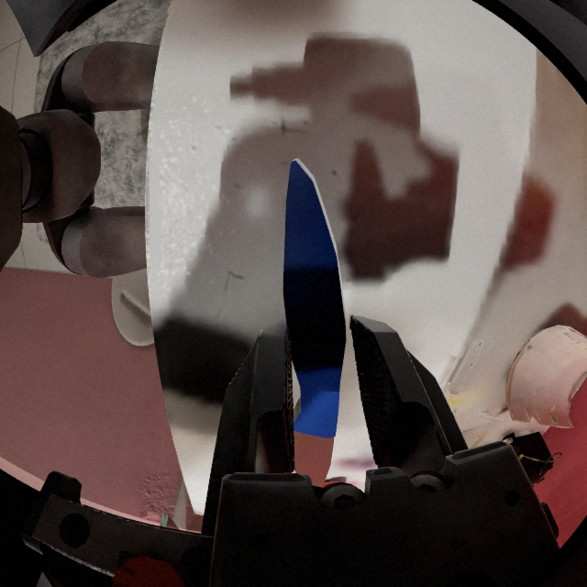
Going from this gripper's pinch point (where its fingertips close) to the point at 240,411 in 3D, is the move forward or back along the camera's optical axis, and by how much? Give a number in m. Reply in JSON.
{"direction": "back", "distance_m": 0.045}

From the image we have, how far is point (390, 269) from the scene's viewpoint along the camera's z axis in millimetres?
166

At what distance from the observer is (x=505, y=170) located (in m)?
0.135

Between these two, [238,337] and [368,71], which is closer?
[368,71]

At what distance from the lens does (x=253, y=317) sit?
0.590ft

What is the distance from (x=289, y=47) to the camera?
11.0cm

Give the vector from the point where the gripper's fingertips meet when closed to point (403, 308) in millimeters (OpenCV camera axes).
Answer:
(61, -1, 71)

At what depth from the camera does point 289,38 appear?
108 millimetres

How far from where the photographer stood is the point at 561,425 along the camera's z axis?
0.650 feet

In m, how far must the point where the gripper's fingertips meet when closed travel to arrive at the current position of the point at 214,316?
0.093

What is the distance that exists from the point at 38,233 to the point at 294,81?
1.453m

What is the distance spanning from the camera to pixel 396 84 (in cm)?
11.8

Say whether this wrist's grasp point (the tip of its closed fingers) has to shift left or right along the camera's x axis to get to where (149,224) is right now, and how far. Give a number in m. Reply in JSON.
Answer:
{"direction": "left", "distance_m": 0.090}

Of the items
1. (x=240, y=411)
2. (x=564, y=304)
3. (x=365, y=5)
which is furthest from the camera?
(x=564, y=304)

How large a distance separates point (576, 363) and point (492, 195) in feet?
0.780

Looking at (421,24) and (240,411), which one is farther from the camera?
(421,24)

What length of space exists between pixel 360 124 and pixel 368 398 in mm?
127

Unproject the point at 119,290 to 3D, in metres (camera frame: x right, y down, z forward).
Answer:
(-0.613, -0.011, 0.918)

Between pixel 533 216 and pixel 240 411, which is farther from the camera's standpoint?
pixel 533 216

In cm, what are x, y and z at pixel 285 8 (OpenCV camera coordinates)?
(-0.4, -14.4, 9.9)

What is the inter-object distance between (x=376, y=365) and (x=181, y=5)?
19.0cm

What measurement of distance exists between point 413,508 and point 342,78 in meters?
0.161

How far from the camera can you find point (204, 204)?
148mm

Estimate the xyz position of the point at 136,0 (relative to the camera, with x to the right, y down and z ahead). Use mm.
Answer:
(-570, -1062, 574)

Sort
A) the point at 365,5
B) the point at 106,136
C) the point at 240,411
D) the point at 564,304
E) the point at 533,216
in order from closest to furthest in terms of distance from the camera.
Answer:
the point at 240,411 → the point at 365,5 → the point at 533,216 → the point at 564,304 → the point at 106,136

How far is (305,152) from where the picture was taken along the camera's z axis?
0.137 m

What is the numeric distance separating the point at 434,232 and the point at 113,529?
7.10 inches
